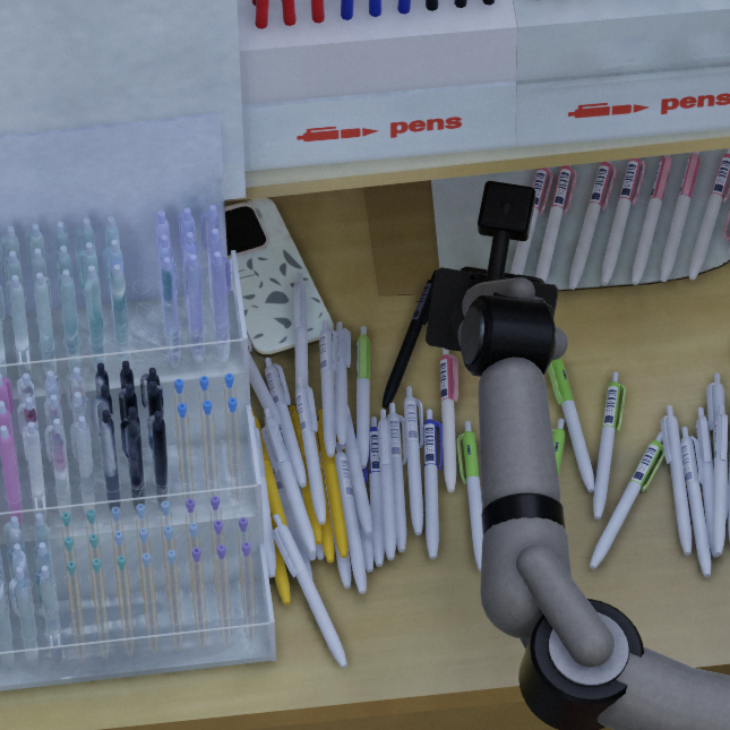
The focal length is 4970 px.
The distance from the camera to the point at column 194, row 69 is 3.8 meters.
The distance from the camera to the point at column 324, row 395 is 4.2 meters.
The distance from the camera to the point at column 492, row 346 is 3.9 meters.
